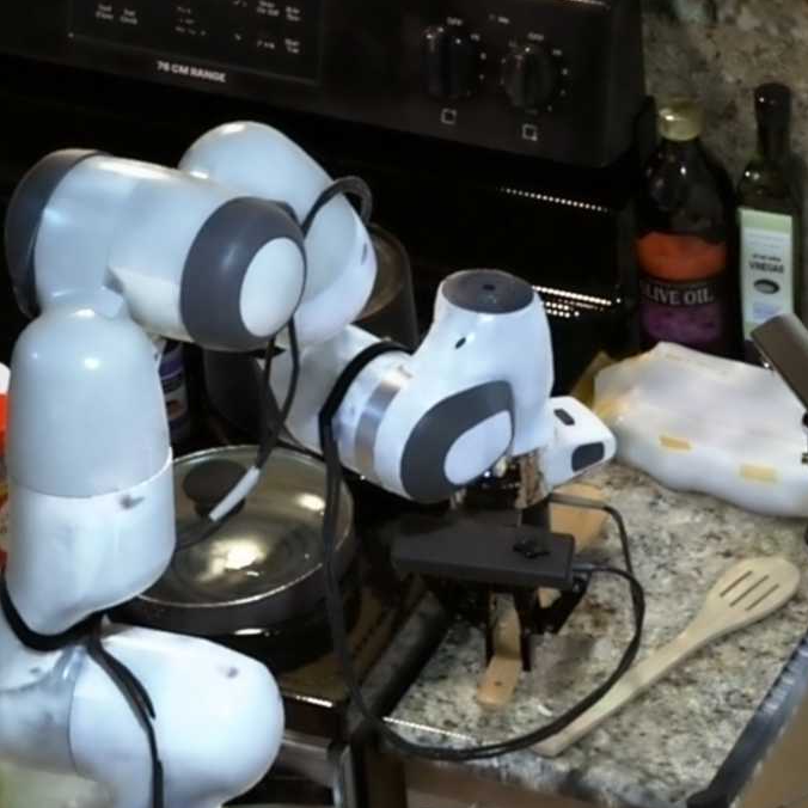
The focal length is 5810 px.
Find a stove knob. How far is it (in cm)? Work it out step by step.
Position in the image: (537, 75)
Edge pixels: (529, 44), (529, 104)
Size in pixels = 104 - 44 = 60 px
True size ~ 4.9 cm
Depth = focal length * true size / size in pixels = 5810 * 4.9 / 60 = 474.5 cm
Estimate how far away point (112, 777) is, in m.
3.99
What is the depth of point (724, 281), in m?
4.82
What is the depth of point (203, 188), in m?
3.89
